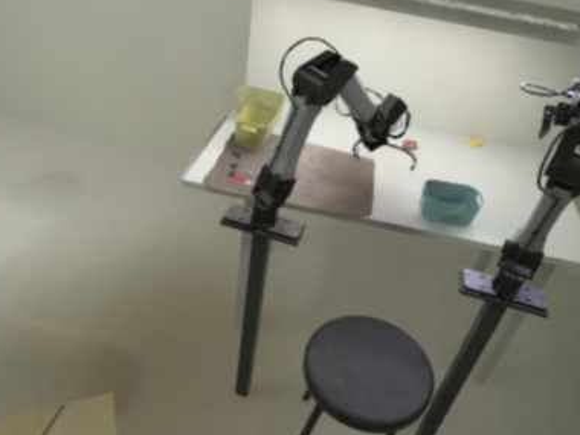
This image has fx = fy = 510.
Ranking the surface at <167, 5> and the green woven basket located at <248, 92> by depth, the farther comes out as the surface at <167, 5>.
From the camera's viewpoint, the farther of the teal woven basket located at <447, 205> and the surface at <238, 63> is the surface at <238, 63>.
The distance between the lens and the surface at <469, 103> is 6.1 feet.
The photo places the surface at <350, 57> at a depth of 6.0 feet.
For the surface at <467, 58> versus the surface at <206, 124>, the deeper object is the surface at <206, 124>.
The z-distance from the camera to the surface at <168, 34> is 8.0 feet.
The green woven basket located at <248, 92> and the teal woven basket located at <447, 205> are 2.8 feet apart.
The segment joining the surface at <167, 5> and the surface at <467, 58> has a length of 4.6 feet.
